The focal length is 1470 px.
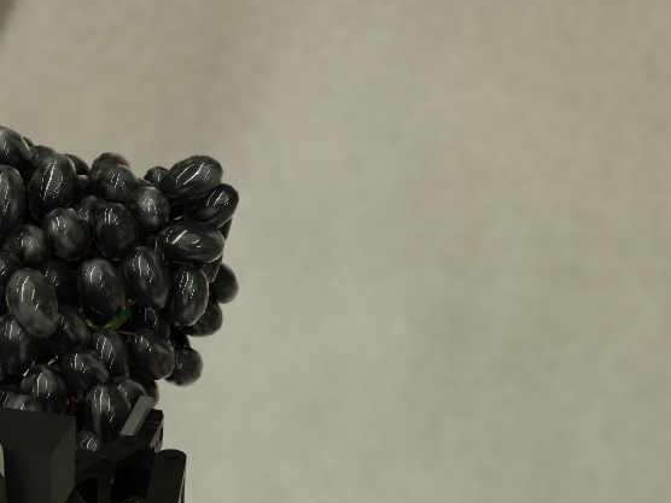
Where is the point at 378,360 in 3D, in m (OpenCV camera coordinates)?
(0.047, 0.119, 1.610)

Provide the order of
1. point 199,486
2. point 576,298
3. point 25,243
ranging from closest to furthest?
1. point 25,243
2. point 199,486
3. point 576,298

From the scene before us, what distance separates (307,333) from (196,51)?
14.67 inches

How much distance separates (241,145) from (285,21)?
173 millimetres

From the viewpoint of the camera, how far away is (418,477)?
1.564m

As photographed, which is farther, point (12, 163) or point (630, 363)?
point (630, 363)

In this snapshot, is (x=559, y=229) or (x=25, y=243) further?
(x=559, y=229)

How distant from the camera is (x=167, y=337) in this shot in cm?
66.2

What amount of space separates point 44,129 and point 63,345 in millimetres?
1117

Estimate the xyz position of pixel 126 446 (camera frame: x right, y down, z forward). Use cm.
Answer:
(-8.2, 7.7, 57.6)

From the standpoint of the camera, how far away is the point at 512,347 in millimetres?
1625

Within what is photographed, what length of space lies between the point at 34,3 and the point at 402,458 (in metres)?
0.693

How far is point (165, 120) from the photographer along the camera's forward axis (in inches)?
67.00

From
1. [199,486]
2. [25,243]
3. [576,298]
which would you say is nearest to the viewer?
[25,243]

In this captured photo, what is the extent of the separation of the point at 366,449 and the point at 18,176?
3.320 ft

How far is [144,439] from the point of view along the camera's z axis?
1.942 ft

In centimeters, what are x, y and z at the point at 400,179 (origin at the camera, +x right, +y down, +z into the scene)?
(7.4, -8.3, 169.3)

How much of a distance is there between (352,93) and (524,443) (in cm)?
45.8

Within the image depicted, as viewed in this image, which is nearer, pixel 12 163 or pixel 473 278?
pixel 12 163

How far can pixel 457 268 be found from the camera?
165.6cm

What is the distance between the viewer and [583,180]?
1.707 m

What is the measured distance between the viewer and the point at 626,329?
1641 mm

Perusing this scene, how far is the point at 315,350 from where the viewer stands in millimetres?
1609
